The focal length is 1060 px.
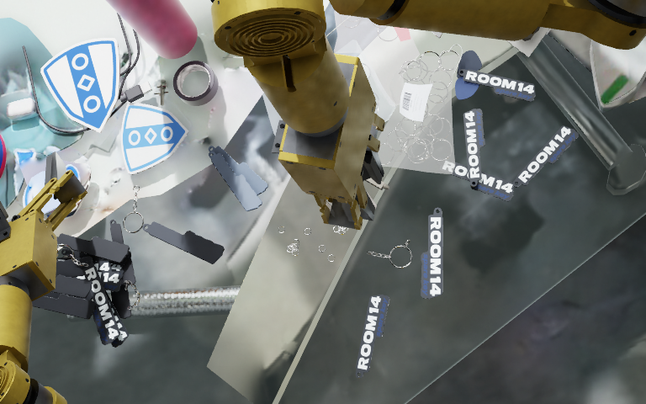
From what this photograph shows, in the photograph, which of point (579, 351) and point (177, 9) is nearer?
point (177, 9)

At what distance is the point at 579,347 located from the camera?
1833 mm

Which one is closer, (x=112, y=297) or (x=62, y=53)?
(x=112, y=297)

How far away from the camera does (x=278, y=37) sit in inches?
23.20

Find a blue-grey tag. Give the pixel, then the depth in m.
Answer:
(251,175), 1.198 m

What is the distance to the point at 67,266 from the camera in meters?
1.195

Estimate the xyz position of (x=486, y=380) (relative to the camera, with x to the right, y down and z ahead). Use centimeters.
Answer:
(28.5, 31.2, 184.7)

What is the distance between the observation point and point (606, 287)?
6.067 ft

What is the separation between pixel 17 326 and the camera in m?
0.930

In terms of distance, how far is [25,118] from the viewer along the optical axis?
1.269 m

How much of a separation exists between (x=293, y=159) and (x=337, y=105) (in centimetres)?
6.1

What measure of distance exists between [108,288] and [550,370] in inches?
36.51

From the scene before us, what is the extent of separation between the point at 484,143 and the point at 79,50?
49.9cm

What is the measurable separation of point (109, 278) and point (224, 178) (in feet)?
0.557

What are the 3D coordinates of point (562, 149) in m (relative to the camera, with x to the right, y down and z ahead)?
(0.258, -0.057, 1.141)

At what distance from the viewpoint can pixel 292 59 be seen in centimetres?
62.1

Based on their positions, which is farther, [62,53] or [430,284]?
[62,53]

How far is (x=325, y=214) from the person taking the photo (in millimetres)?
861
